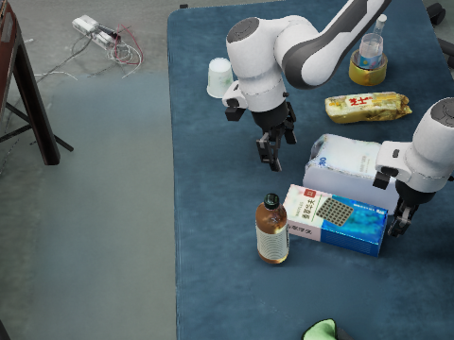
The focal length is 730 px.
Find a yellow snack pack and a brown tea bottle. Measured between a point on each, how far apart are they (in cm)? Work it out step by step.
Yellow snack pack: at (386, 109), depth ≈ 172.8 cm
Brown tea bottle: at (278, 244), depth ≈ 146.7 cm
Difference in the image plane ≈ 42.3 cm
Depth difference = 172.8 - 146.7 = 26.1 cm
Total distance = √(difference in the image plane² + depth difference²) = √(42.3² + 26.1²) = 49.7 cm
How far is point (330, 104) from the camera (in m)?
1.755
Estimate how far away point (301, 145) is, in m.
1.741
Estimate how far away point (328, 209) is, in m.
1.550
